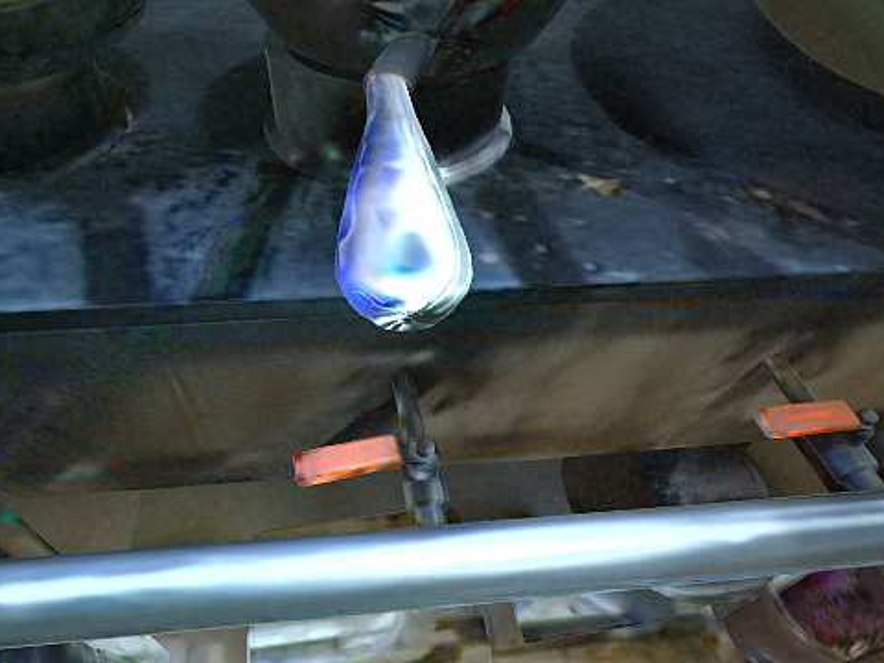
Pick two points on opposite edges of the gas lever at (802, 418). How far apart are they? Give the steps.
True size ≈ 5.4 cm
Edge pixels: (756, 423), (854, 414)
Apparent size = √((854 - 756)² + (423 - 414)²) = 98 px
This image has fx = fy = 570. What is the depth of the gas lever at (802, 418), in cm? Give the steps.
Distance = focal length × true size / apparent size = 570 × 5.4 / 98 = 31.4 cm
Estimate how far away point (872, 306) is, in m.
0.359
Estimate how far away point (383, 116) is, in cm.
20.5
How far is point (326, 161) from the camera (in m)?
0.374
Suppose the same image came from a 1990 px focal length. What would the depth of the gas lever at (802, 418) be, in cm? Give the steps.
Distance = focal length × true size / apparent size = 1990 × 5.4 / 98 = 109.7 cm
